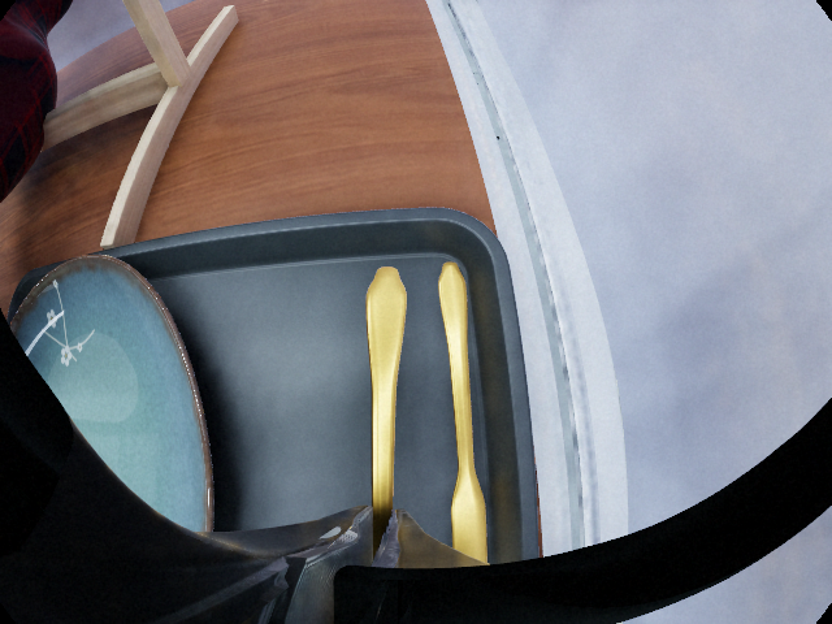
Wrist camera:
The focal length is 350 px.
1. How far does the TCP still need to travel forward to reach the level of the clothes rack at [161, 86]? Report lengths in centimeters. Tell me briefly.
15.6 cm along the approach axis.
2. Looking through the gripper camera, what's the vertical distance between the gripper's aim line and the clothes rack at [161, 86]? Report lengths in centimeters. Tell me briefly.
Should be 19.4 cm up.
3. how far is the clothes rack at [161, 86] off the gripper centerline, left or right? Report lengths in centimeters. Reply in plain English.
18.9 cm to the left to line up with the clothes rack at [161, 86].
